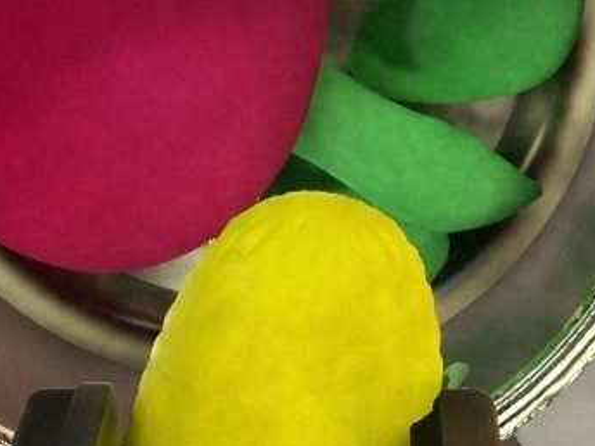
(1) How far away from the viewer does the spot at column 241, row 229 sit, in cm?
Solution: 12.4
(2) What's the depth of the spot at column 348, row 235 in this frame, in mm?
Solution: 121
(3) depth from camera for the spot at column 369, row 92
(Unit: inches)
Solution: 9.2
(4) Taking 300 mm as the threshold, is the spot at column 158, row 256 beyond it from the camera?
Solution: No
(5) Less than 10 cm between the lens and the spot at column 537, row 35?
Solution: No
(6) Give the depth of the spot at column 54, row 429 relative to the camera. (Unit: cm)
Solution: 12.4
